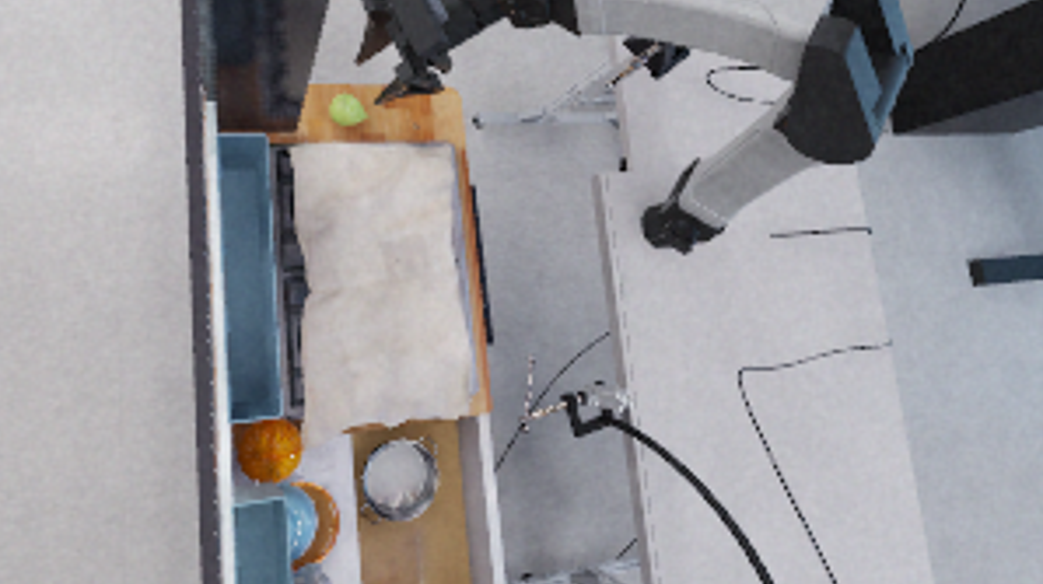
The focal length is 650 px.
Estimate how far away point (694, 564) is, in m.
0.784
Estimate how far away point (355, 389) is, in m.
0.680
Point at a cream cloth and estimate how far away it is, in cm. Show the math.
Pixel: (362, 298)
Edge pixels: (374, 147), (388, 426)
Size in pixels = √((388 − 374)² + (426 − 147)²) = 279 px
Physical size ≈ 30.9 cm
Depth = focal length × physical size / size in pixels = 650 × 30.9 / 279 = 72.0 cm
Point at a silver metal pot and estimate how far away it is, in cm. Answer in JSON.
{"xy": [400, 466], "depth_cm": 82.3}
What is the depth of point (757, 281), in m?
0.877
